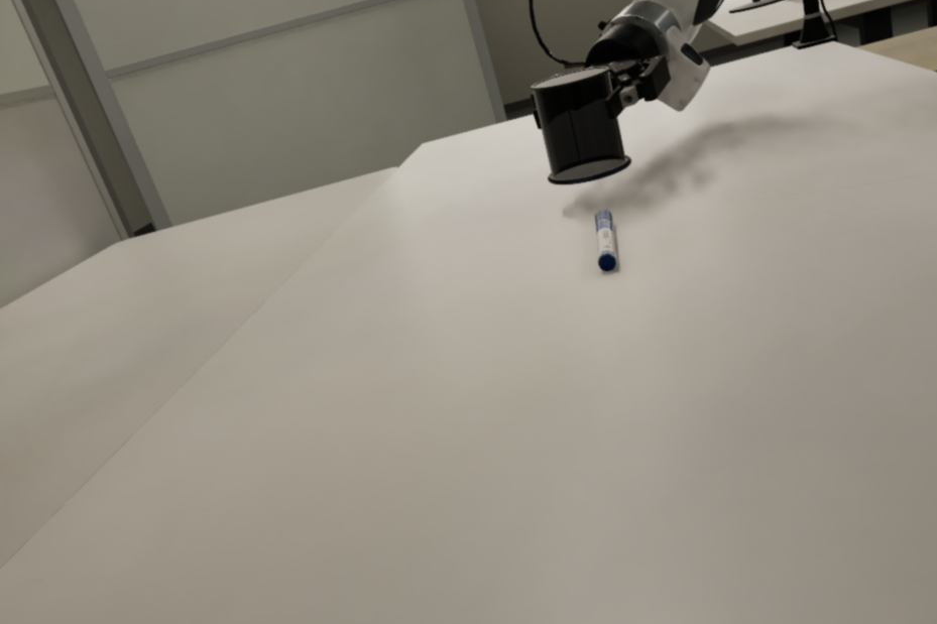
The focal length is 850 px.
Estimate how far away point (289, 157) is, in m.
2.01
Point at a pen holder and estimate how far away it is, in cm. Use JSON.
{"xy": [572, 128], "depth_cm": 85.7}
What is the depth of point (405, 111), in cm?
215.4
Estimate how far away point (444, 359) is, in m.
0.62
